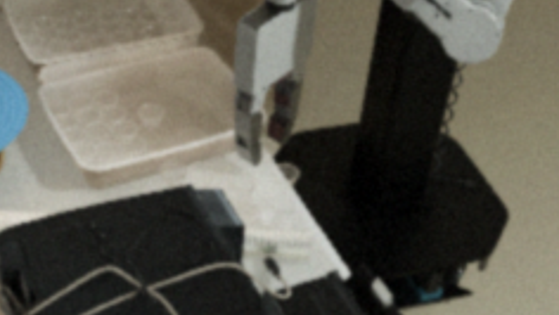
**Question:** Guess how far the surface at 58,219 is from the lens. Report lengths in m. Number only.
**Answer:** 1.3

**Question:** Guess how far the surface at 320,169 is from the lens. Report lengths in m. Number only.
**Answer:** 2.4

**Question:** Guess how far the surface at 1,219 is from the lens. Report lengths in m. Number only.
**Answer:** 1.5

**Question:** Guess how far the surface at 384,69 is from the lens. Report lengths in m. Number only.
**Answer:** 2.1

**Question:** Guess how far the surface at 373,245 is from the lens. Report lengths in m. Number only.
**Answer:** 2.3

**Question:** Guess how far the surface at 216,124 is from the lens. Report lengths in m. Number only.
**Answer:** 1.8

